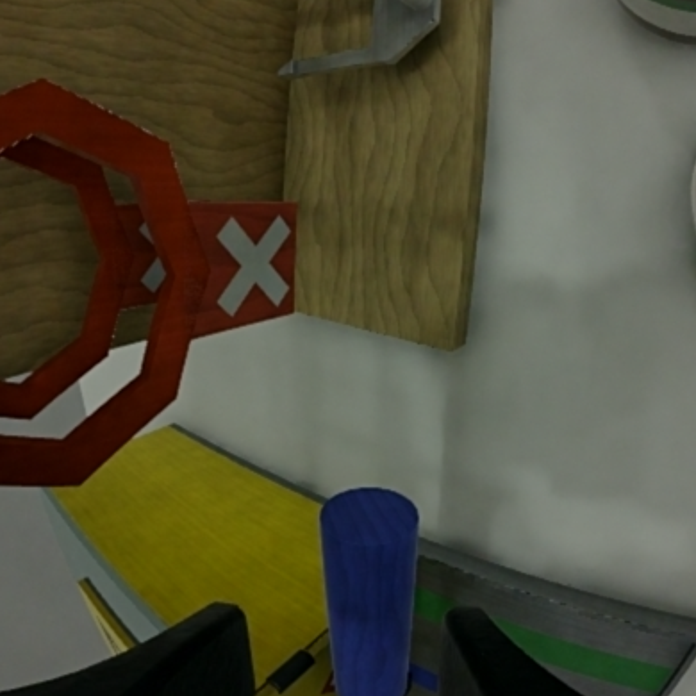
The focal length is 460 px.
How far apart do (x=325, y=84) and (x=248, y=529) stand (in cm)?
15.7

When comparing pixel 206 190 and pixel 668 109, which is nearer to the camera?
pixel 668 109

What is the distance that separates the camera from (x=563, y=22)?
0.09 meters

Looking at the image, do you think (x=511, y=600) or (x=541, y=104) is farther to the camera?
(x=511, y=600)

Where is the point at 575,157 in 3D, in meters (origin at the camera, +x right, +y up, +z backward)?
(0.057, 0.048, -0.099)

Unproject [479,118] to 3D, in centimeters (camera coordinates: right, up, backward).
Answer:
(3.3, 5.9, -10.5)

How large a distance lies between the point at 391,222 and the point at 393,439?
0.07 meters

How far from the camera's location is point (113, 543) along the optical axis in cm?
14.8

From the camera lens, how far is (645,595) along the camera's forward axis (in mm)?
108

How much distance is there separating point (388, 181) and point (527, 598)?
0.14 meters

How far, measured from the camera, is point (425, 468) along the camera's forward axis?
0.15 m

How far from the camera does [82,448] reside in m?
0.05

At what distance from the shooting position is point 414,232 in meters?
0.12

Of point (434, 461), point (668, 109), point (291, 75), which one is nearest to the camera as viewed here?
point (668, 109)

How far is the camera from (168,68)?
0.10m

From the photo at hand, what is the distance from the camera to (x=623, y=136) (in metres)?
0.09

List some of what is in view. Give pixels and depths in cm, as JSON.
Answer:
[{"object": "red octagonal ring", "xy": [211, 243], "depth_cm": 6.4}]

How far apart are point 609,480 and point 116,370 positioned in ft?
0.98
